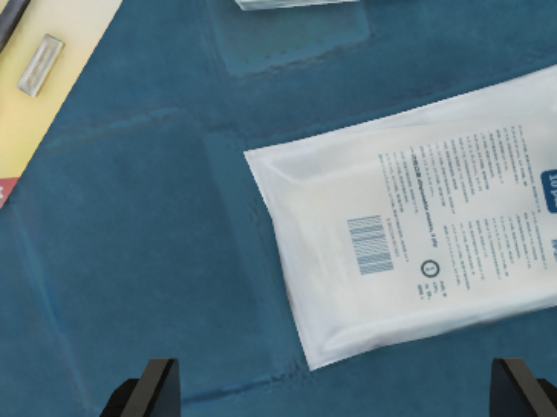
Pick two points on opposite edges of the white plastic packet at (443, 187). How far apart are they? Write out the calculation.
Real size: about 16.5 cm
Opposite edges: (420, 106), (482, 325)
Size in the image = sqrt((482 - 420)^2 + (325 - 106)^2) = 228 px
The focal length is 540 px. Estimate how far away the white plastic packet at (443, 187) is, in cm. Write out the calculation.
Distance = focal length * real size / size in the image = 540 * 16.5 / 228 = 39.1 cm
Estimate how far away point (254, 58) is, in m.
0.371
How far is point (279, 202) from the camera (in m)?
0.380
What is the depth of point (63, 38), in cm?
36.5
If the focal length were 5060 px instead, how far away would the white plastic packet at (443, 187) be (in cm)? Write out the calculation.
Distance = focal length * real size / size in the image = 5060 * 16.5 / 228 = 366.2 cm
